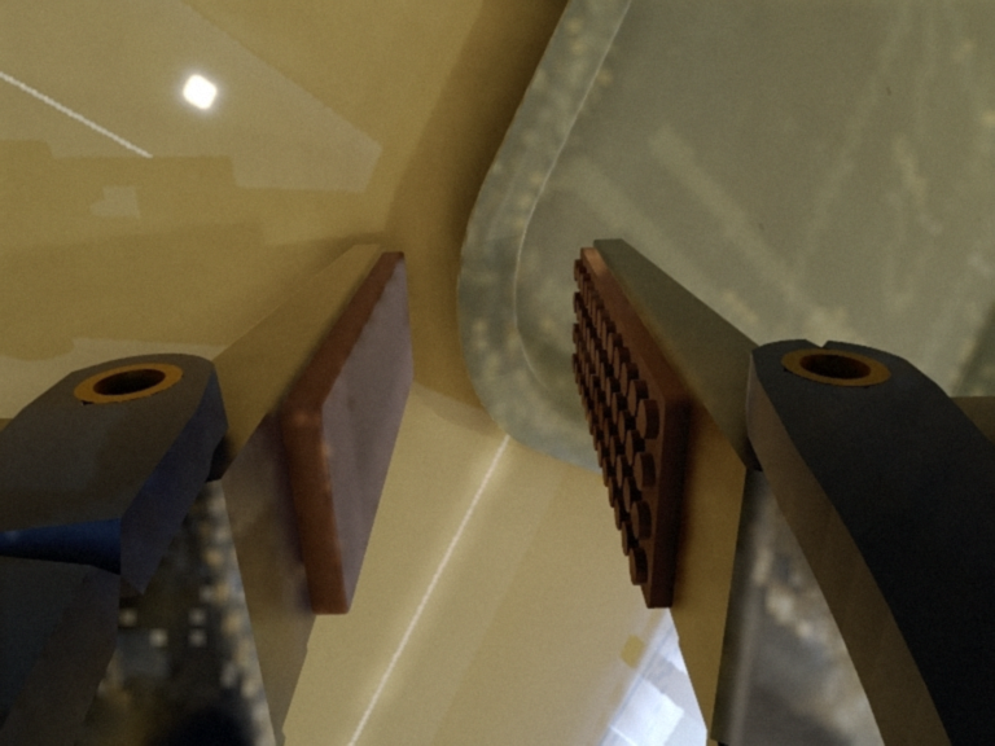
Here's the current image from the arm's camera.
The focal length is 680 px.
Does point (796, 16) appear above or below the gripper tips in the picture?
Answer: above
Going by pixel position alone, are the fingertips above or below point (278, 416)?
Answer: above
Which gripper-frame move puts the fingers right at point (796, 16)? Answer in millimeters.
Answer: 71 to the right / 47 up / 79 forward
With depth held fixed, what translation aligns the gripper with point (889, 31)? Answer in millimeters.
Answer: 107 to the right / 46 up
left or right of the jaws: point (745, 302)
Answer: right
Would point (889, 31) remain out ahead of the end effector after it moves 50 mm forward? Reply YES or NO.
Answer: YES
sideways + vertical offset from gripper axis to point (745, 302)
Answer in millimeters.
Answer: 67 to the right / 21 down
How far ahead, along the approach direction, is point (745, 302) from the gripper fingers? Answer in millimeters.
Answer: 76
